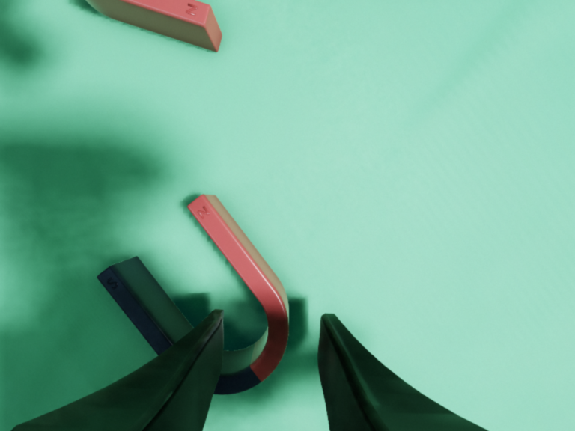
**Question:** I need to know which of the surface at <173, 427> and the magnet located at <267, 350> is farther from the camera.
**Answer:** The magnet located at <267, 350> is the more distant one.

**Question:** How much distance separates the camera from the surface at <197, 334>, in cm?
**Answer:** It's 8.7 centimetres away.

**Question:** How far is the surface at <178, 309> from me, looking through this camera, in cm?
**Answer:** Its depth is about 13.3 centimetres.

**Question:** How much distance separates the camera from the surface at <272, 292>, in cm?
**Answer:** Roughly 11.3 centimetres from the viewpoint.

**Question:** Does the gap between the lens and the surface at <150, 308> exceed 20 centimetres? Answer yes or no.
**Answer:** no

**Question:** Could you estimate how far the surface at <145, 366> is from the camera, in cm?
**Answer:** Somewhere near 7.0 centimetres.

